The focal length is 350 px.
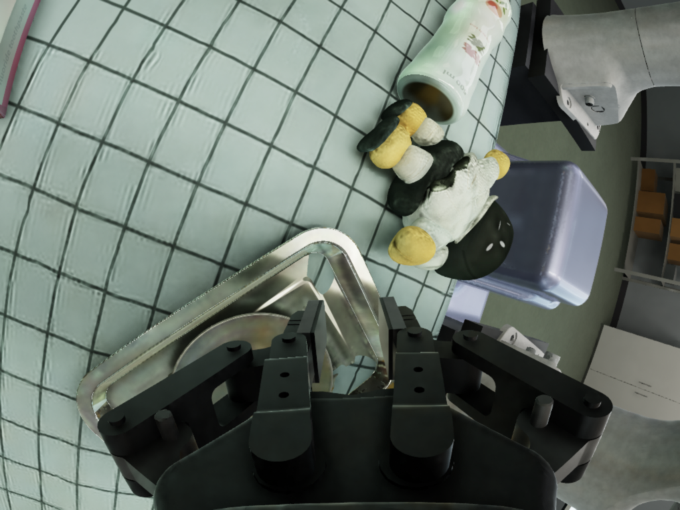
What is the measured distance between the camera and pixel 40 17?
0.132 meters

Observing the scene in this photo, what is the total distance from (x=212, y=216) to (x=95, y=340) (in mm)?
123

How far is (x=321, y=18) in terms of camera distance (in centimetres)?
23.2

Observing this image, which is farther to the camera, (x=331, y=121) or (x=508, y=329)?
(x=508, y=329)

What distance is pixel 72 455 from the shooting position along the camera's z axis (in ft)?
0.609

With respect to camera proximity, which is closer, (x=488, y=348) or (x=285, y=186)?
(x=488, y=348)

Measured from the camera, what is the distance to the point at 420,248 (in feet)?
0.750

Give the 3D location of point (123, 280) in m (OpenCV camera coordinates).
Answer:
(-0.145, 0.017, 0.199)

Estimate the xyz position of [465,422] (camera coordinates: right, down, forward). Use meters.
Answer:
(0.029, 0.038, 0.069)

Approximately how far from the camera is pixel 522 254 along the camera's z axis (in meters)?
0.465

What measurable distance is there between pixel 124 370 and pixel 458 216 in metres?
0.267

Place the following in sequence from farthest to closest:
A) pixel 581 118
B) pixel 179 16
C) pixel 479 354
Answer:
pixel 581 118
pixel 179 16
pixel 479 354

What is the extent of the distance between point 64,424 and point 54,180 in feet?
0.593

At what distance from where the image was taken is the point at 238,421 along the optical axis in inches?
4.02

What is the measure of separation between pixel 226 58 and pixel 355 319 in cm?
23.2

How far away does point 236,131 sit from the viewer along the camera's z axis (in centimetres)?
22.3

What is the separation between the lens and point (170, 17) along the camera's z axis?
18.2cm
